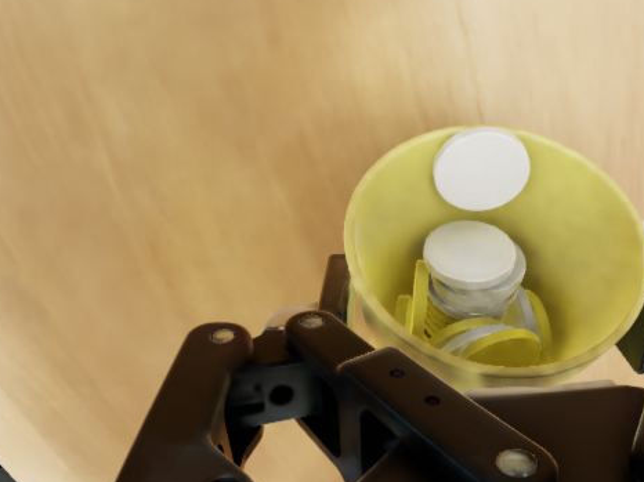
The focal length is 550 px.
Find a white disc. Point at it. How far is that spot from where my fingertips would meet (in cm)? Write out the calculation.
Where the fingertips would meet: at (474, 269), depth ≈ 17.1 cm
White disc: at (498, 158), depth ≈ 15.5 cm
Forward = object depth - fingertip depth = 15.5 - 17.1 = -1.6 cm
Right of the fingertips ≈ 0.4 cm
Down from the fingertips ≈ -3.4 cm
Total distance = √(forward² + right² + down²) = √((-1.6)² + 0.4² + (-3.4)²) = 3.8 cm
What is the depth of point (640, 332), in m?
0.131
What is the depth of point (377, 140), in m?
0.203
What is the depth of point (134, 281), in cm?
22.9
